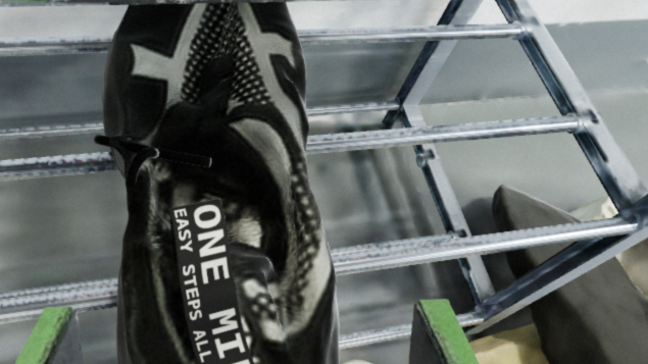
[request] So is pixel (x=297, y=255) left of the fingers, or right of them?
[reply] Right
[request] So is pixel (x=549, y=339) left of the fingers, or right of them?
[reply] Right
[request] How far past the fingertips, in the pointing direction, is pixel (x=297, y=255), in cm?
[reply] Around 4.1 centimeters
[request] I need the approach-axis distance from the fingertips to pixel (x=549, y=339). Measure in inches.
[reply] Around 6.5 inches
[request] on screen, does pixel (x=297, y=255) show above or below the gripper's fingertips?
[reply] Above
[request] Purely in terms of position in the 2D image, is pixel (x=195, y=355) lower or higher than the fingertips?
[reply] Lower
